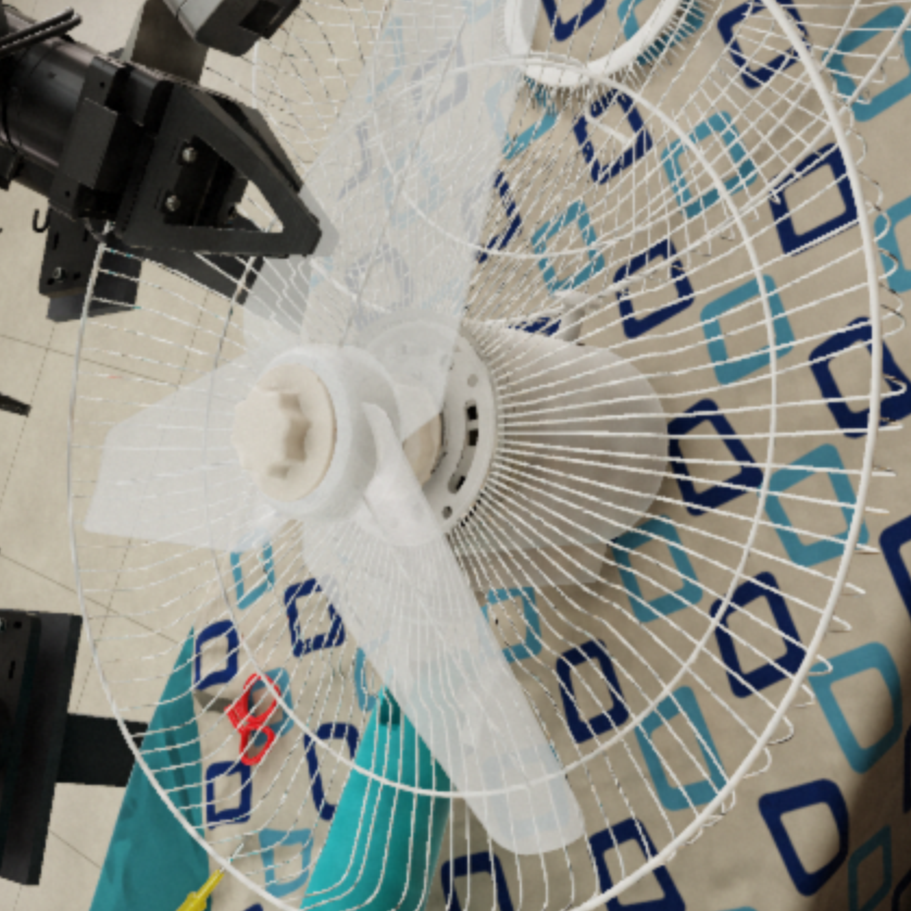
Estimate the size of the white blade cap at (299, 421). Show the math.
Real size: about 4.6 cm
Endpoints: (250, 471), (328, 393)
Size in pixels = sqrt((328 - 250)^2 + (471 - 393)^2) = 110 px
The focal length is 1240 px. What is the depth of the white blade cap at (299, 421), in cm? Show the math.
Depth = focal length * real size / size in pixels = 1240 * 4.6 / 110 = 51.9 cm
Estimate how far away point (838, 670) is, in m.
0.583
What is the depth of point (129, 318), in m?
2.218
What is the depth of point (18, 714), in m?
0.937
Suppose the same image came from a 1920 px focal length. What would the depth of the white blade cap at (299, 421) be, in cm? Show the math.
Depth = focal length * real size / size in pixels = 1920 * 4.6 / 110 = 80.3 cm
